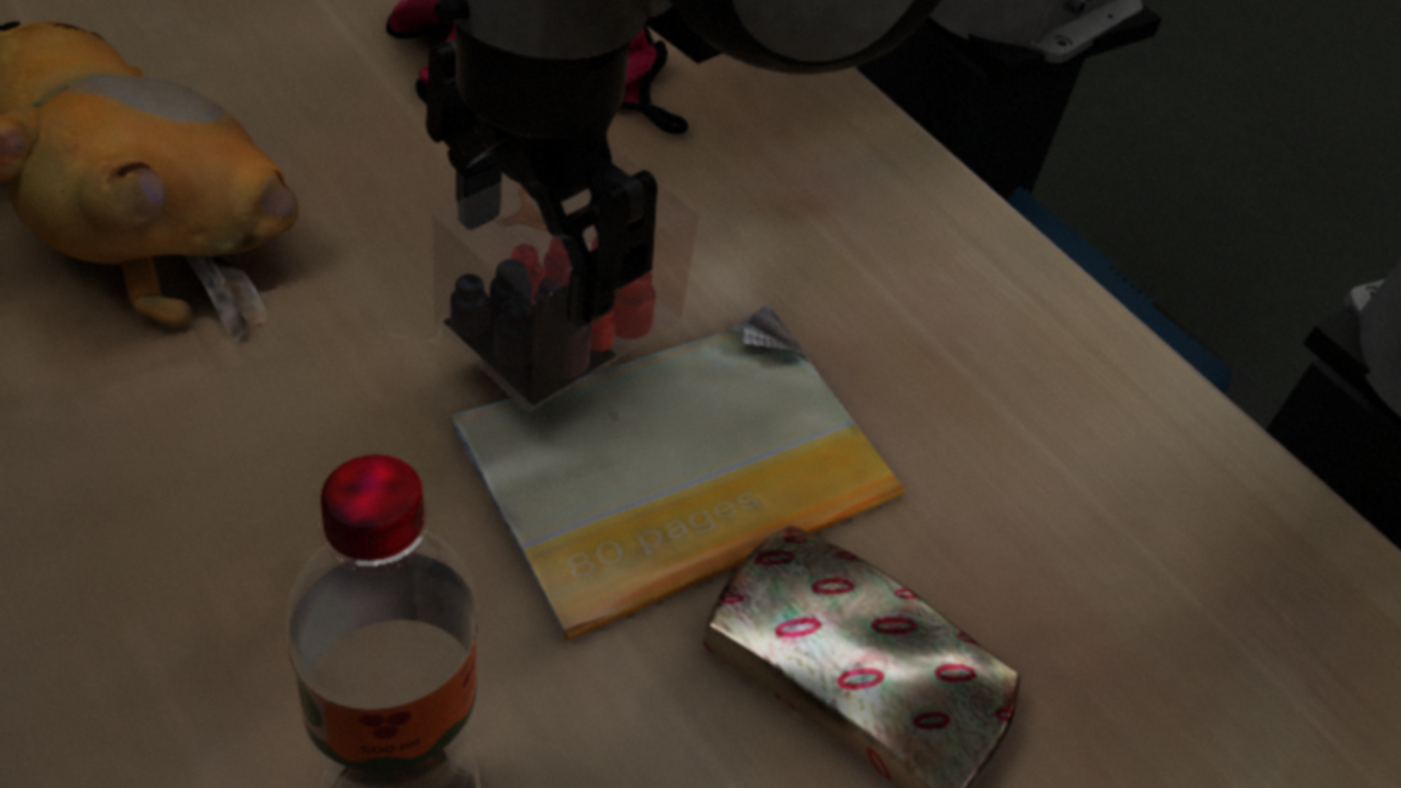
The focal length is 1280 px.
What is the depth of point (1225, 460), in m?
0.818
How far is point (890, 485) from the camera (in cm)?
73.7
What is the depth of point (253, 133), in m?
0.835
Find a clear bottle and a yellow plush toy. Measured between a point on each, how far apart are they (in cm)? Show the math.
Clear bottle: at (368, 638), depth ≈ 40.9 cm
Yellow plush toy: at (112, 138), depth ≈ 66.4 cm
Offset in the image plane ≈ 30.2 cm
Depth offset = 66.4 - 40.9 = 25.5 cm
Total distance = √(offset in the image plane² + depth offset²) = √(30.2² + 25.5²) = 39.5 cm
